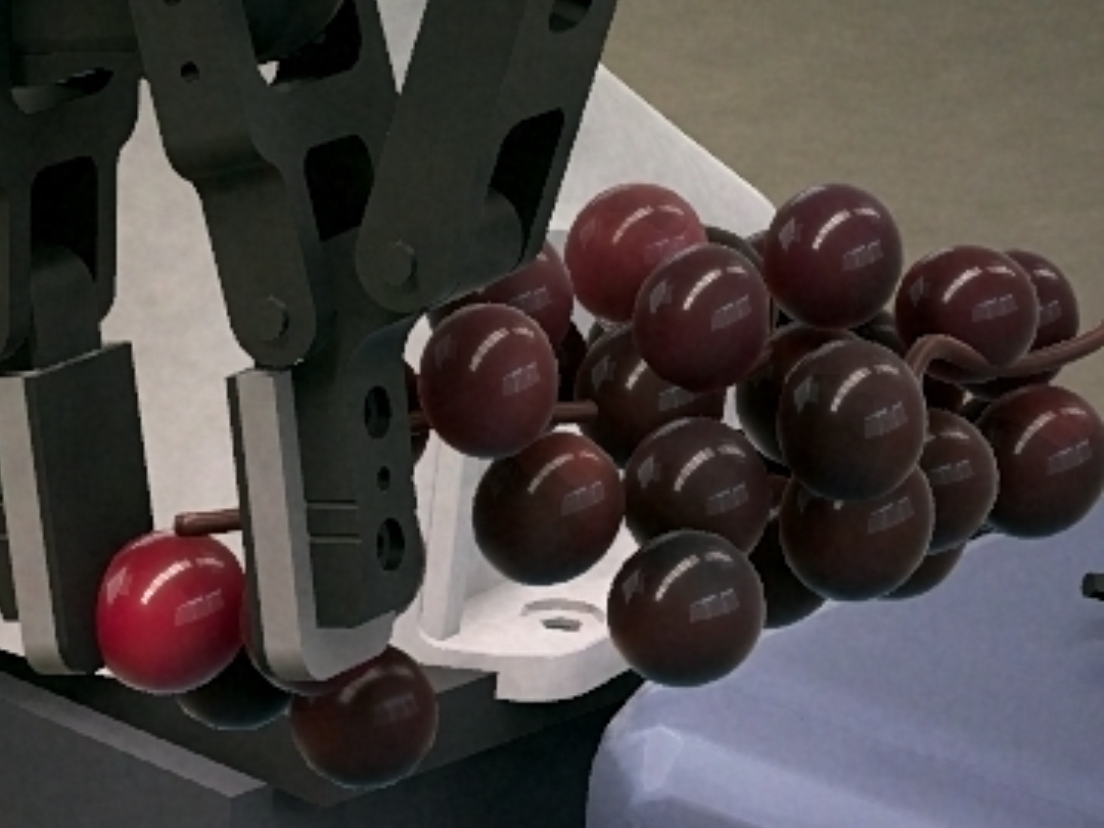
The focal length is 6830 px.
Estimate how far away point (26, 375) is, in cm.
81.9
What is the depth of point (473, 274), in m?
0.789
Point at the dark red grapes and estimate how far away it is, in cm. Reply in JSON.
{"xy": [872, 430], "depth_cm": 84.5}
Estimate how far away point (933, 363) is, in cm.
88.4
